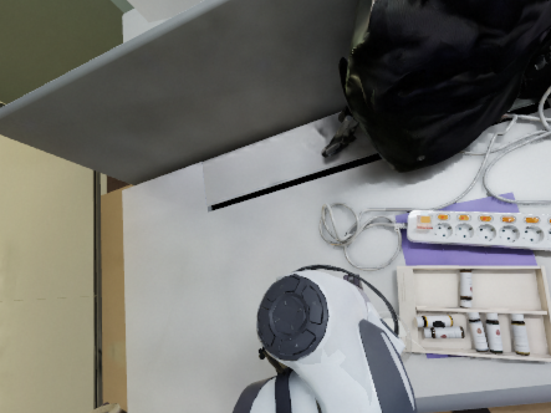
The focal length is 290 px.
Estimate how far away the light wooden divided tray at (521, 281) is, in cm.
59.0
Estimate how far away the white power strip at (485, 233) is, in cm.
62.3
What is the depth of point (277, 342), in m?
0.236
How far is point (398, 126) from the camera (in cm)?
58.1
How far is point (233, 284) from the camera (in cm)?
82.0
